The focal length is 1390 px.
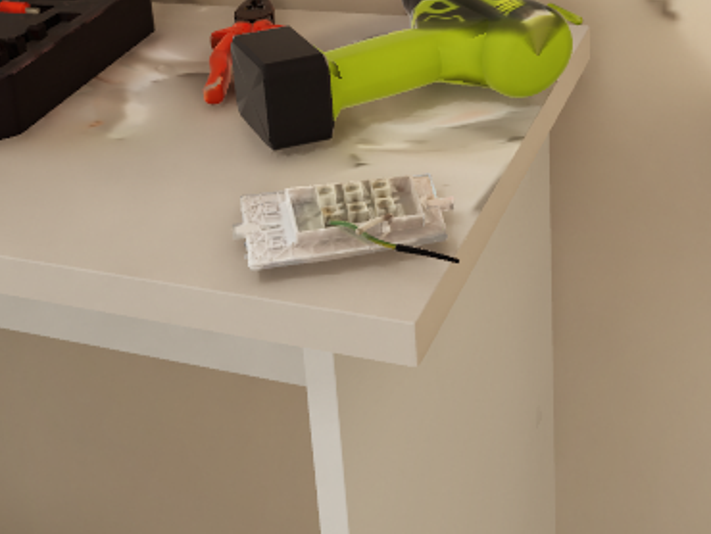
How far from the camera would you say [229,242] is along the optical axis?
770 millimetres

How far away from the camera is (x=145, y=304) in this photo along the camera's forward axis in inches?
29.37

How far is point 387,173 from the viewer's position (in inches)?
32.96

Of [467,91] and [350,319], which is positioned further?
[467,91]

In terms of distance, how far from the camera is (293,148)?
2.891 ft

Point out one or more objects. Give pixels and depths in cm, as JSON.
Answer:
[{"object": "green cordless drill", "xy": [460, 43], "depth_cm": 90.0}, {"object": "white socket plate", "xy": [335, 221], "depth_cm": 73.8}]

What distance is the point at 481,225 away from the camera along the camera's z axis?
78.7 centimetres

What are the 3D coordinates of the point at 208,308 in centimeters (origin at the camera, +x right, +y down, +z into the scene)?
(-7.7, 2.2, 72.9)

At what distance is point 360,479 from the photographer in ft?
2.658

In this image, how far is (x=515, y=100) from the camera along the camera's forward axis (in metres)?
0.926

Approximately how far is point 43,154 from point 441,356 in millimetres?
292

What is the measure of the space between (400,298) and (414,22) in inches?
11.92

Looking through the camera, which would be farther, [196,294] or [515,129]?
[515,129]

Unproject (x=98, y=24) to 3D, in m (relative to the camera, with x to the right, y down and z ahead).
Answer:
(-0.192, -0.182, 1.026)

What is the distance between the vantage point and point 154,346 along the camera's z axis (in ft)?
4.259

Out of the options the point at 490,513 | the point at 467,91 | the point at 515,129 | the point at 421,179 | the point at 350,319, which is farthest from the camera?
the point at 490,513

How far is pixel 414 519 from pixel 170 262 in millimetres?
263

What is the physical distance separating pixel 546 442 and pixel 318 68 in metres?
0.480
